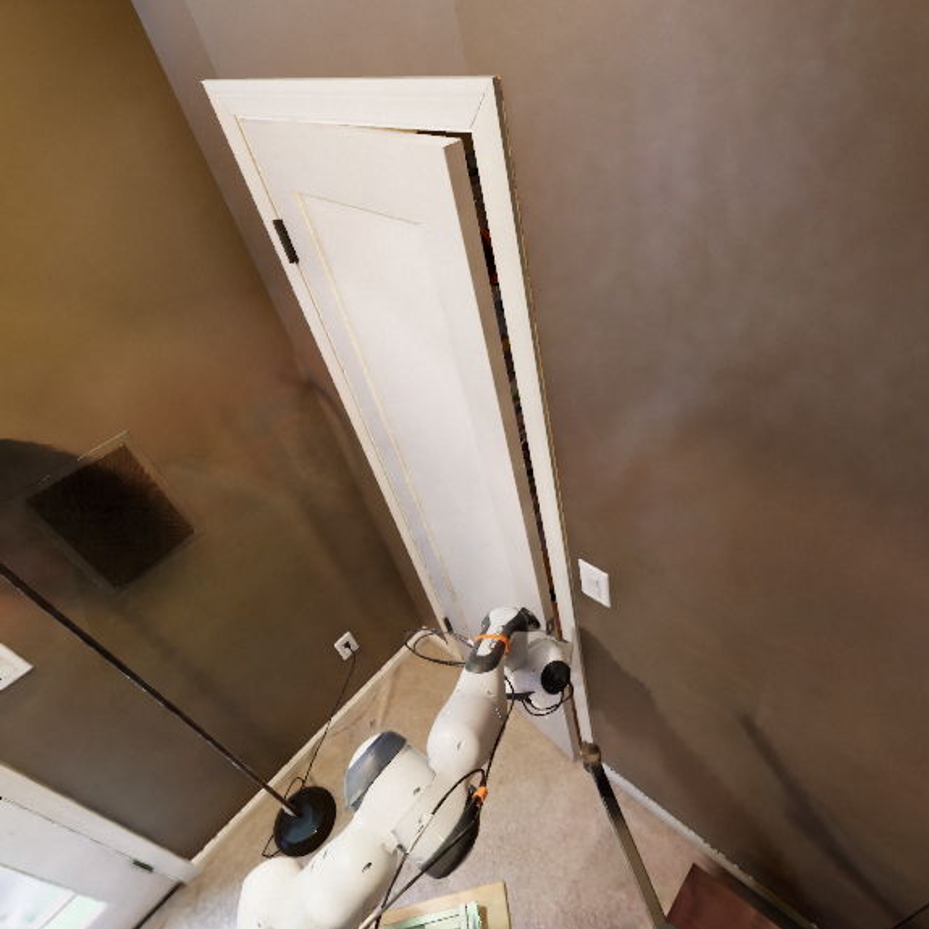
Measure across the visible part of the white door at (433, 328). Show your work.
Actual size ≈ 112.7 cm
Endpoints: (349, 126), (555, 621)
Size in pixels = √((555 − 349)² + (621 − 126)²) = 536 px
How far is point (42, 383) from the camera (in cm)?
118.9
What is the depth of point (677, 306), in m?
0.702
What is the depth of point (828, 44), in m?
0.463
